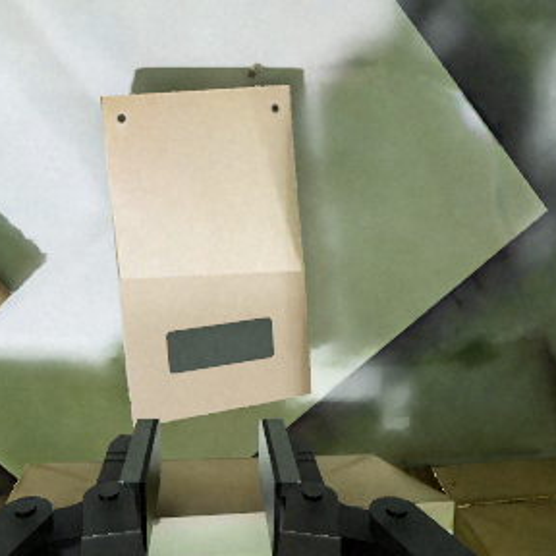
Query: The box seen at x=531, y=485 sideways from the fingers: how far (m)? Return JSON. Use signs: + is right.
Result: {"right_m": 0.255}
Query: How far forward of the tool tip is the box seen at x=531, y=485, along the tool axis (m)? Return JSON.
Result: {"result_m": 0.263}
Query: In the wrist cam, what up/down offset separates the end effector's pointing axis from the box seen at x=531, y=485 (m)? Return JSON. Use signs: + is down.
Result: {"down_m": 0.181}
